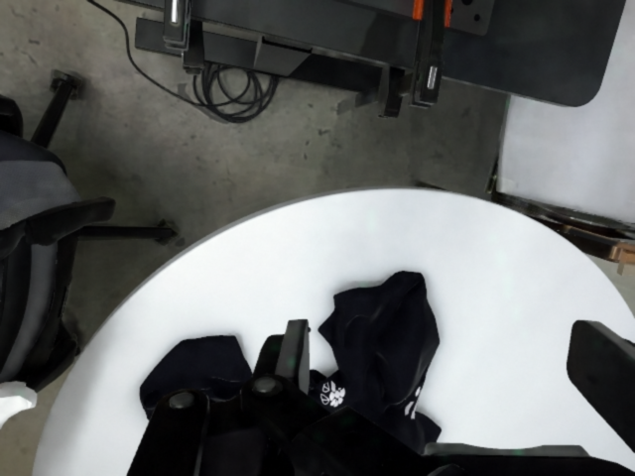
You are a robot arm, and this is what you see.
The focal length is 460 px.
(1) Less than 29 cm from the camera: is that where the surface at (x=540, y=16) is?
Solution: No
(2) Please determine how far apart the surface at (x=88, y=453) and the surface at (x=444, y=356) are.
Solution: About 46 cm
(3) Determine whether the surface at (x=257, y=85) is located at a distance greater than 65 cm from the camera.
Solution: Yes
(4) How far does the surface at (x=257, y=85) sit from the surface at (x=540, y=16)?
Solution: About 85 cm
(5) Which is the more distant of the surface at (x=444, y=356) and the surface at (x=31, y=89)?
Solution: The surface at (x=31, y=89)
